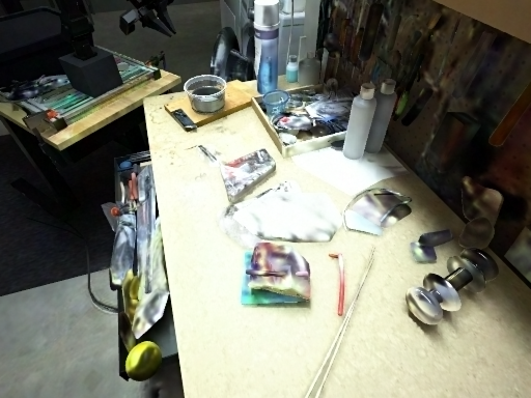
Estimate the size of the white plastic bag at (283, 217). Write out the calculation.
Real size: about 21.6 cm
Opposite edges: (233, 217), (341, 217)
Size in the image = 341 - 233 = 108 px
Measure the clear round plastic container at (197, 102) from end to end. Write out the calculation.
Real size: about 9.9 cm
Opposite edges: (187, 94), (225, 94)
Size in the image = 225 - 187 = 38 px
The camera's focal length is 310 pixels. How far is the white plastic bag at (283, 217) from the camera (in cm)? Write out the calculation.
Depth = focal length * real size / size in the image = 310 * 21.6 / 108 = 62.0 cm
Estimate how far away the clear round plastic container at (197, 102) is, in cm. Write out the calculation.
Depth = focal length * real size / size in the image = 310 * 9.9 / 38 = 80.8 cm
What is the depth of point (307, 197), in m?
0.626
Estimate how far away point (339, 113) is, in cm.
84.4
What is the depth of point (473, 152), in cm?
58.5
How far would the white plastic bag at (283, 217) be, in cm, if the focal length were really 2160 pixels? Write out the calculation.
Depth = focal length * real size / size in the image = 2160 * 21.6 / 108 = 432.0 cm
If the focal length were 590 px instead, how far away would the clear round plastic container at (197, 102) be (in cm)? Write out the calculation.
Depth = focal length * real size / size in the image = 590 * 9.9 / 38 = 153.7 cm
